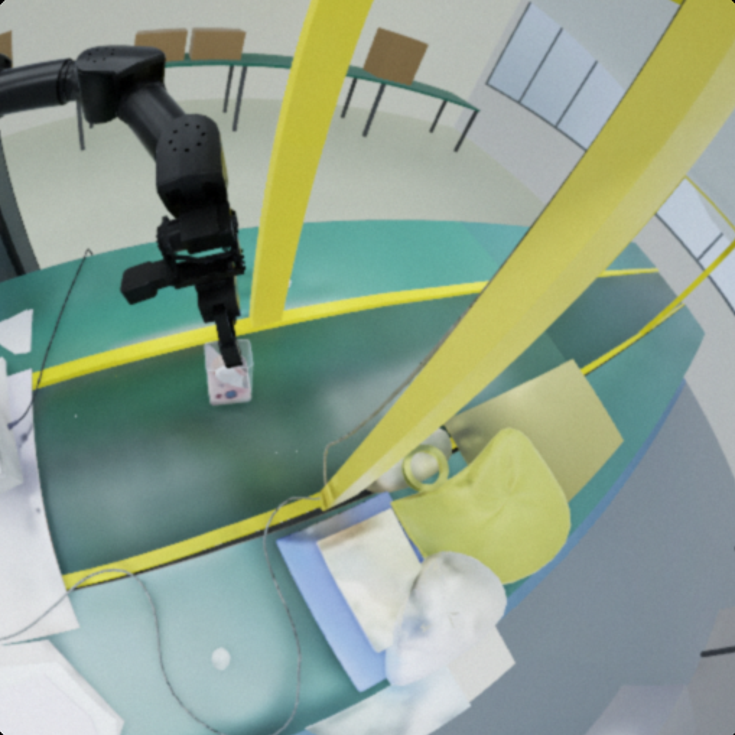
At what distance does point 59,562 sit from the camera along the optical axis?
0.403 metres

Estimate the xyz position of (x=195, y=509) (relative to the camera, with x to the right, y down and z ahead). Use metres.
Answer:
(-0.313, 0.257, 0.562)

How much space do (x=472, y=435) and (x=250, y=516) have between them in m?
0.531

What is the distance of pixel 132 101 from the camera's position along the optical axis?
1.037 ft

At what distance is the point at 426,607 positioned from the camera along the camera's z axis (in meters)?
0.530

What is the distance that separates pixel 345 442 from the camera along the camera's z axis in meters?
0.735

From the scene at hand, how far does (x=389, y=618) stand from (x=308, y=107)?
830mm

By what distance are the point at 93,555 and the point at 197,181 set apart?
62.8cm

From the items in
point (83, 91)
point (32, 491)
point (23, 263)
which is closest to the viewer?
point (83, 91)

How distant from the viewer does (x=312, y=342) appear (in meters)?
0.847

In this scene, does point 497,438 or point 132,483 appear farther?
point 497,438

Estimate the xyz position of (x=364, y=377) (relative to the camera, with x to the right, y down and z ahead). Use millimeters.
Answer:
(-7, 24, 840)

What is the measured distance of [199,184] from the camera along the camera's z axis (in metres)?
0.319

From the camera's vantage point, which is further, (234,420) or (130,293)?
(234,420)

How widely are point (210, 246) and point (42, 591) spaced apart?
2.153 ft

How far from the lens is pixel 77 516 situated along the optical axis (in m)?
0.464

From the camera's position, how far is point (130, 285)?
0.384 m
